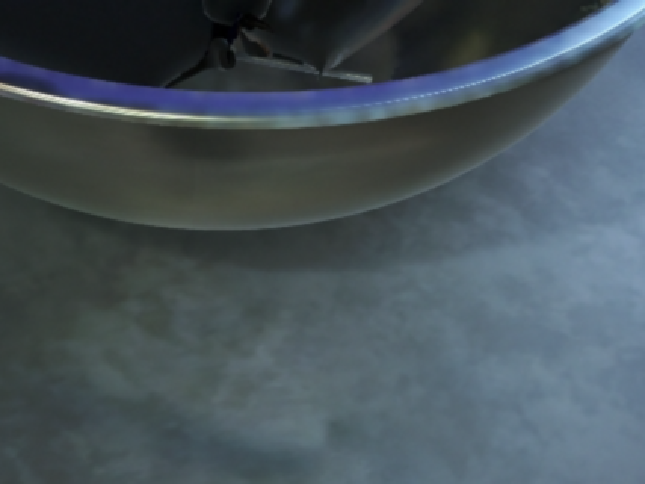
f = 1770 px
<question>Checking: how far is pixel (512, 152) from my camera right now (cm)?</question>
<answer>The depth at pixel (512, 152) is 36.7 centimeters.</answer>
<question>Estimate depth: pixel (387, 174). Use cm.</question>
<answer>The distance between the lens and pixel (387, 174) is 29.0 centimeters.</answer>
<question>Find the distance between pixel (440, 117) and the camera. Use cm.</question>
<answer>Judging by eye, pixel (440, 117) is 27.9 centimeters from the camera.</answer>
